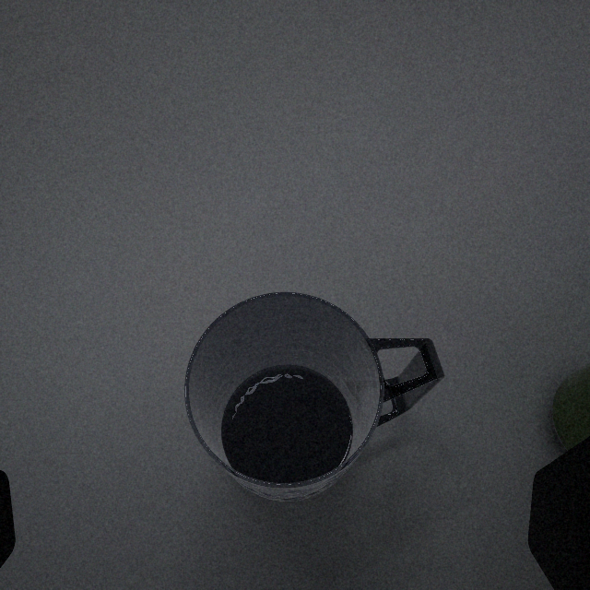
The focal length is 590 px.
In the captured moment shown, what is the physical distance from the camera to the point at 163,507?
0.302 m

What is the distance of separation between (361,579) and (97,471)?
146mm

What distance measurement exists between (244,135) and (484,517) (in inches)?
10.69

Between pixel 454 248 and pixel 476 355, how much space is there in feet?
0.224

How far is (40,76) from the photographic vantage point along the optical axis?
413mm

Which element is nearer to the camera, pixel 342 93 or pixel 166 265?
pixel 166 265

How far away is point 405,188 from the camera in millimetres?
377

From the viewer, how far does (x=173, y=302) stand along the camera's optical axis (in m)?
0.346

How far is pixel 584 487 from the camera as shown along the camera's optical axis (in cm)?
6.7

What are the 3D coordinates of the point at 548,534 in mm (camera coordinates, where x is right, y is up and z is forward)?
(33, -31, 77)

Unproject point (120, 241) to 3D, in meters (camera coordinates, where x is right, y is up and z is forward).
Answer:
(-0.107, 0.033, 0.362)

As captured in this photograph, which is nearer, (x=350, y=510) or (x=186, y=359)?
(x=350, y=510)

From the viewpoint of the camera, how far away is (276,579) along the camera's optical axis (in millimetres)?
289

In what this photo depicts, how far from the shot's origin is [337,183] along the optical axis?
1.242 ft

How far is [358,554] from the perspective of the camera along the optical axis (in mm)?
293

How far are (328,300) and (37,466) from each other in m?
0.182

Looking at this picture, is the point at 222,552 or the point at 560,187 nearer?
the point at 222,552
